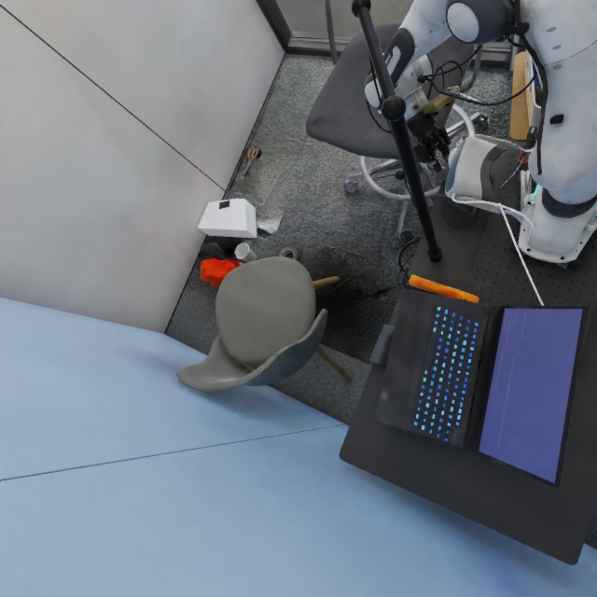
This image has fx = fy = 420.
Euclidean distance the white carton near x=225, y=216 to the grey office chair near x=343, y=124: 1.08 m
depth reading for the laptop near x=520, y=349: 0.94 m
the white carton near x=225, y=216 depth (from camera): 2.40 m
nearer the camera, the grey office chair near x=343, y=124 or the armchair near x=280, y=292: the grey office chair
distance camera to the spot at pixel x=403, y=326: 1.10 m
